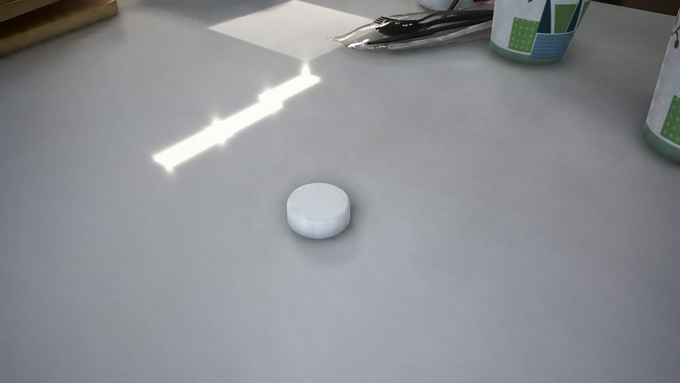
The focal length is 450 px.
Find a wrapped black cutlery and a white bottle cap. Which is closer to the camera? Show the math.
Wrapped black cutlery: at (414, 26), depth ≈ 37.3 cm
White bottle cap: at (331, 212), depth ≈ 19.9 cm
Comparison: 19.9 < 37.3
Answer: white bottle cap
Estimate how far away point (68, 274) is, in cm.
18.2
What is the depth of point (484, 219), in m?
0.214
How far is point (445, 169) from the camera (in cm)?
24.5
